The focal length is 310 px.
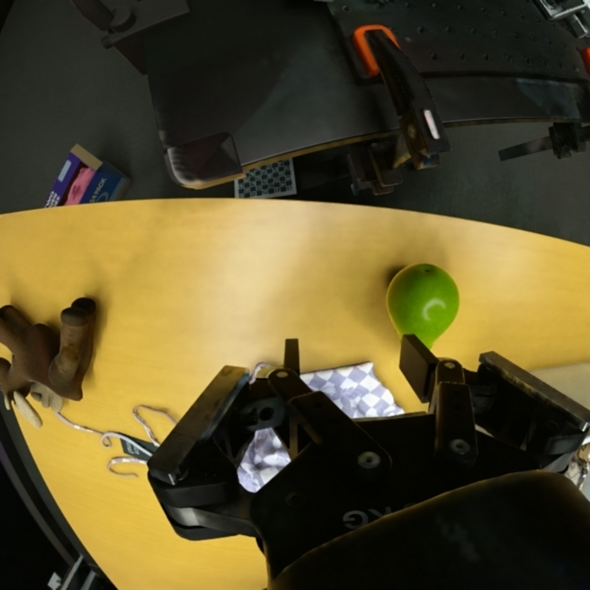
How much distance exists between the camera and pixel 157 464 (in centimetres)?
6.3

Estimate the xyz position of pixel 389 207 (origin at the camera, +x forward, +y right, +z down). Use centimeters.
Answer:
(99.4, 32.7, -30.3)

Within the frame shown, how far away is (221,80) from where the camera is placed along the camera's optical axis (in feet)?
0.572

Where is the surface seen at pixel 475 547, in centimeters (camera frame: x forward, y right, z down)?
(2.5, 2.3, 3.2)

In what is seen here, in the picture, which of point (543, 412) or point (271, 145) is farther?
point (271, 145)

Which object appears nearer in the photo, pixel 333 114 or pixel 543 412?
pixel 543 412

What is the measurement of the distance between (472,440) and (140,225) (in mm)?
311

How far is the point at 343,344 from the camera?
11.97 inches

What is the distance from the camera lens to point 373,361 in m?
0.309

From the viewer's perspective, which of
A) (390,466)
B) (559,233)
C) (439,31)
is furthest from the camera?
(559,233)

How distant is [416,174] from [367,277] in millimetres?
870

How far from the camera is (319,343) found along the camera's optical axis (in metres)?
0.304

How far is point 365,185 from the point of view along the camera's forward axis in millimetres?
275

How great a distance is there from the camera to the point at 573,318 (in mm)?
302

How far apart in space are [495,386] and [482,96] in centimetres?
21.4

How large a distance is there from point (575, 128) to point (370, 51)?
0.269m

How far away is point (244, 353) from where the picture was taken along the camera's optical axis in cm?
30.6
